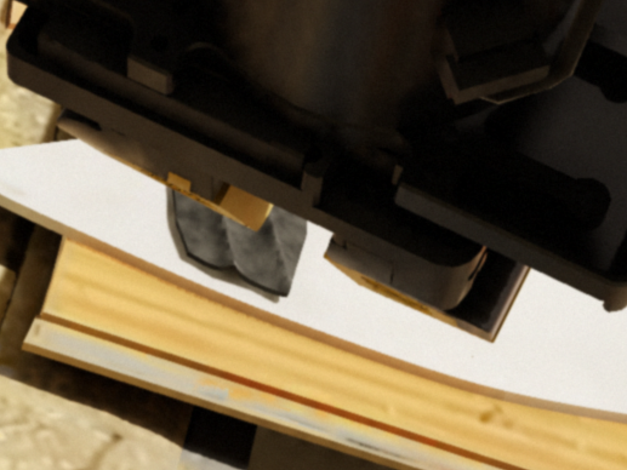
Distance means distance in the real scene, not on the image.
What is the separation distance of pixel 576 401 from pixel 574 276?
9.65 inches

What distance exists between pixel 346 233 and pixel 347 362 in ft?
0.713

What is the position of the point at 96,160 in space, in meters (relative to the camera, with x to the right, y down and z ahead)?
(-0.045, -0.015, 0.687)

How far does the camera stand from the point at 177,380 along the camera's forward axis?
653mm

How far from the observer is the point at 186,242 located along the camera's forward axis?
2.208 ft

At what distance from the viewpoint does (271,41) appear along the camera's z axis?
429 millimetres

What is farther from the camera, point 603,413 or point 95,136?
point 603,413

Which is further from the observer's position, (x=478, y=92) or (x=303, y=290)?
(x=303, y=290)

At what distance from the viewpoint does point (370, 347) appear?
0.671 meters

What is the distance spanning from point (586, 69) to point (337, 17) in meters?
0.050

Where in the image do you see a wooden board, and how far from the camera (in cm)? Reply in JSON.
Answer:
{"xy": [399, 425], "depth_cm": 66.1}

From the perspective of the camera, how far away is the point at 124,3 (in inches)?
17.51

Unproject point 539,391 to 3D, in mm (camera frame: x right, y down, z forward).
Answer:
(46, 32, 678)

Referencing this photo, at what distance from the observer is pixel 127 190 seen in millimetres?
683

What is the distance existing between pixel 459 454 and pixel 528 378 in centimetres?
2.7

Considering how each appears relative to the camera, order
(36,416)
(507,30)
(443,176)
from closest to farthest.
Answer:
(507,30)
(443,176)
(36,416)

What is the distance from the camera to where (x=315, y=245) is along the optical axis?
0.690 meters

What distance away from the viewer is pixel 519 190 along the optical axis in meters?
0.442
